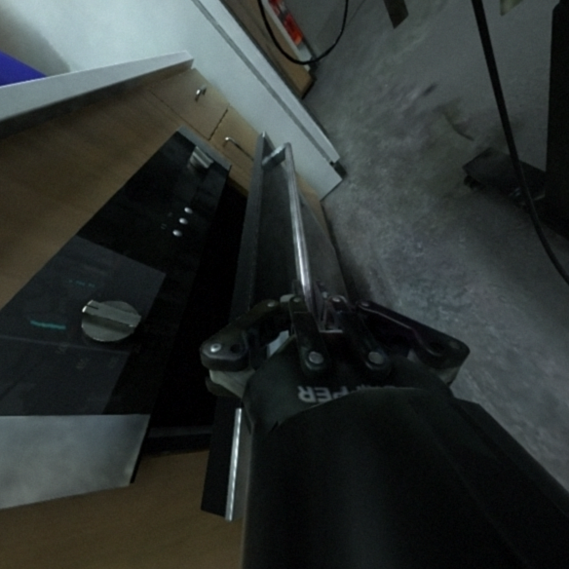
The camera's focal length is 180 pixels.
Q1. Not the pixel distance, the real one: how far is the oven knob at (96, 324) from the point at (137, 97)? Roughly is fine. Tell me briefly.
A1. Somewhere around 52 cm.

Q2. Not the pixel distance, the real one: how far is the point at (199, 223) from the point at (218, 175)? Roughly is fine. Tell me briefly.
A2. Somewhere around 18 cm.

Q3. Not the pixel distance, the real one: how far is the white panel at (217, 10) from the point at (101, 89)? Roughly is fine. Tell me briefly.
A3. Somewhere around 72 cm.

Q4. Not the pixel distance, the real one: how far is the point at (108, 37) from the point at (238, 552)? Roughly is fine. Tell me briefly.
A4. Somewhere around 142 cm.

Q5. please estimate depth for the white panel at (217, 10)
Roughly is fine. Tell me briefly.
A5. Around 65 cm.

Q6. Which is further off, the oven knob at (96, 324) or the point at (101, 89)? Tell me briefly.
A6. The point at (101, 89) is deeper.

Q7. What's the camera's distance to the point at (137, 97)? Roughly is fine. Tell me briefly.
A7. It's about 39 cm away.

